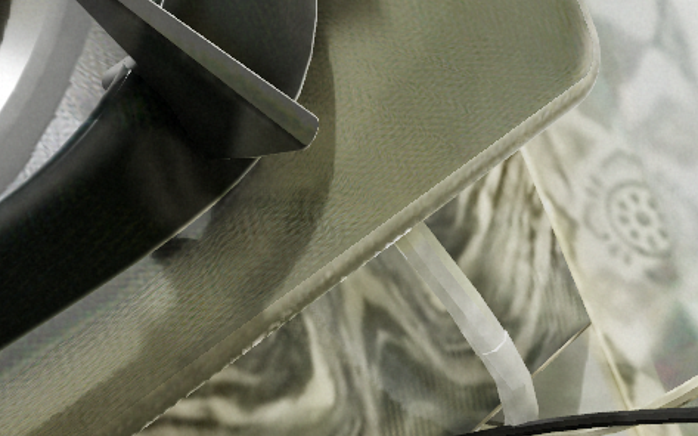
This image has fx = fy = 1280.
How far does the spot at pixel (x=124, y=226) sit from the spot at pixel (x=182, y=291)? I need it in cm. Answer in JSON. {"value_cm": 4}
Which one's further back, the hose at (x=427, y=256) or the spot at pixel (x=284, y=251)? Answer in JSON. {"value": "hose at (x=427, y=256)"}
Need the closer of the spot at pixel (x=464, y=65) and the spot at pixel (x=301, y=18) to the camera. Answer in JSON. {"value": "spot at pixel (x=301, y=18)"}
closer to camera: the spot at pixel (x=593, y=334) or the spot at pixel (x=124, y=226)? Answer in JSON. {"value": "spot at pixel (x=124, y=226)"}
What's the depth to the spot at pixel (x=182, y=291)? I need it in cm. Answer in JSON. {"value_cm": 27}
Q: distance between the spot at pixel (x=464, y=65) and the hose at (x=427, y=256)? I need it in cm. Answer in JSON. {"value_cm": 15}
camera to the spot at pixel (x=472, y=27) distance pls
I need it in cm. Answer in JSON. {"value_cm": 32}
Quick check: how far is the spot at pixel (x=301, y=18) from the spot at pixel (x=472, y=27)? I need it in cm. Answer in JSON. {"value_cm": 7}
